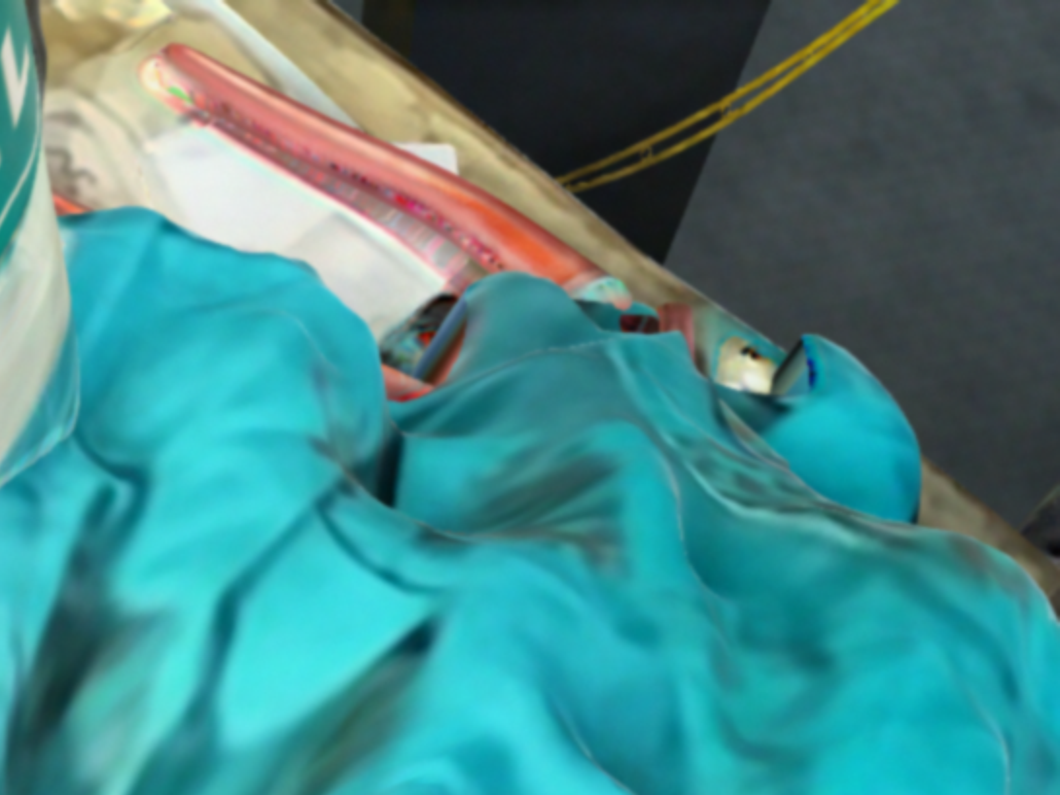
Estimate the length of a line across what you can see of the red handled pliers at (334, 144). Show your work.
Physical size ≈ 11.5 cm
Edges: (162, 48), (625, 308)
Size in the image = √((625 − 162)² + (308 − 48)²) = 531 px
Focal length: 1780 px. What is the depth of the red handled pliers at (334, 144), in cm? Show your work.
Depth = focal length × physical size / size in the image = 1780 × 11.5 / 531 = 38.5 cm
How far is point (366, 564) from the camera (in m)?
0.268
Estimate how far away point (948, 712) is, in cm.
25.0
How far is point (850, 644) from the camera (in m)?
0.262
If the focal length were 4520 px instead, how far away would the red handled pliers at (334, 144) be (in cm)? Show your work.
Depth = focal length × physical size / size in the image = 4520 × 11.5 / 531 = 97.9 cm
